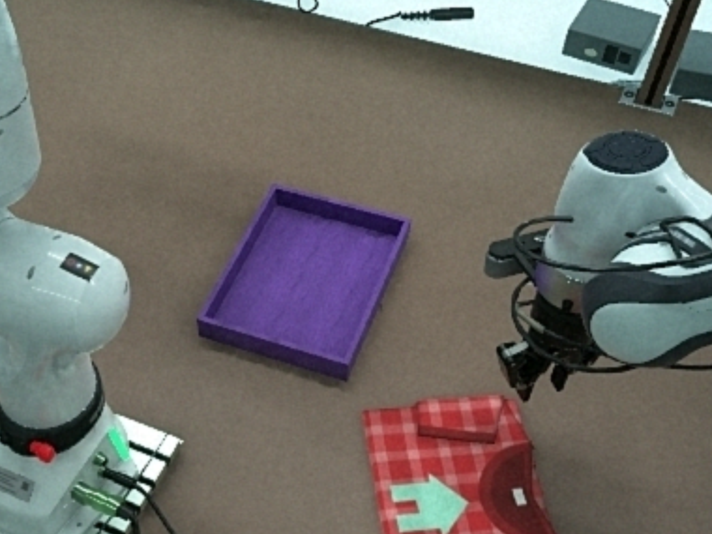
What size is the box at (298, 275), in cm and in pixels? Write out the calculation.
Real size: about 22.4 cm
Edges: (232, 255), (382, 301)
Size in the image = sqrt((382 - 232)^2 + (301 - 255)^2) = 157 px
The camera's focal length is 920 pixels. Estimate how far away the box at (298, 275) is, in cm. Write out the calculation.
Depth = focal length * real size / size in the image = 920 * 22.4 / 157 = 131.3 cm
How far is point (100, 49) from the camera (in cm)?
168.9
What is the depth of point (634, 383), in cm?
122.3
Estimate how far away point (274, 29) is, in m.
1.702
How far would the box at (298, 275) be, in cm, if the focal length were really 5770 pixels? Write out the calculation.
Depth = focal length * real size / size in the image = 5770 * 22.4 / 157 = 823.2 cm
